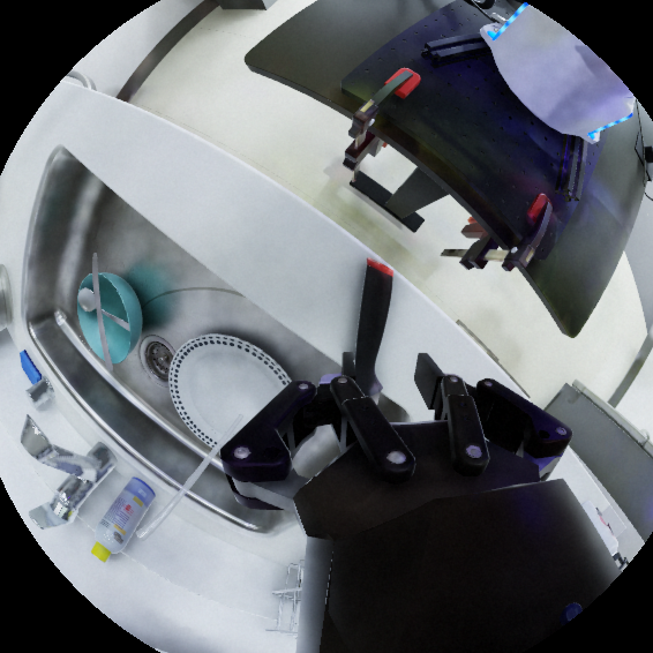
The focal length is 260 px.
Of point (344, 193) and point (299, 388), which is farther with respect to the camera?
point (344, 193)

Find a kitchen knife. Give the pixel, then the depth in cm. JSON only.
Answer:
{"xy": [373, 316], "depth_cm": 20.7}

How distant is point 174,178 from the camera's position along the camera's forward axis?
196 millimetres

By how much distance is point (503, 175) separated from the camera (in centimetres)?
19.5

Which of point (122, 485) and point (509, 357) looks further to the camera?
point (509, 357)

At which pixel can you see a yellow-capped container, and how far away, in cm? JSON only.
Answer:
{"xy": [139, 500], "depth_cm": 31.5}

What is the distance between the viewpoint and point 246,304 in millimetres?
377

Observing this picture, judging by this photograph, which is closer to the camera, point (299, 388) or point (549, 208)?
point (299, 388)

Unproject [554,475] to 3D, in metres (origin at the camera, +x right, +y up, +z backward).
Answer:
(0.425, -0.286, -0.287)

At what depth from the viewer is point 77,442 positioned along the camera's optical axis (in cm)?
33.4

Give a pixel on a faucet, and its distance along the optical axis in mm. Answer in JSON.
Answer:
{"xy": [99, 459], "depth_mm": 307}

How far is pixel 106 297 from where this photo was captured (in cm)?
38.5

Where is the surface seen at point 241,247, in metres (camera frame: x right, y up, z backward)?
(-0.076, 0.070, -0.214)

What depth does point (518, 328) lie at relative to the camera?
105.9 cm

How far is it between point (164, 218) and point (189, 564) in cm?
59.9

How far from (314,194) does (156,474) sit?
105.9 cm

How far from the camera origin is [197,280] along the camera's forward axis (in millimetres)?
372

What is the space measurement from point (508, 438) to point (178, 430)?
22.69 inches

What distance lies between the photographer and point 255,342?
39.5 cm

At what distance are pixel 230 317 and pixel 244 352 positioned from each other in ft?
0.194
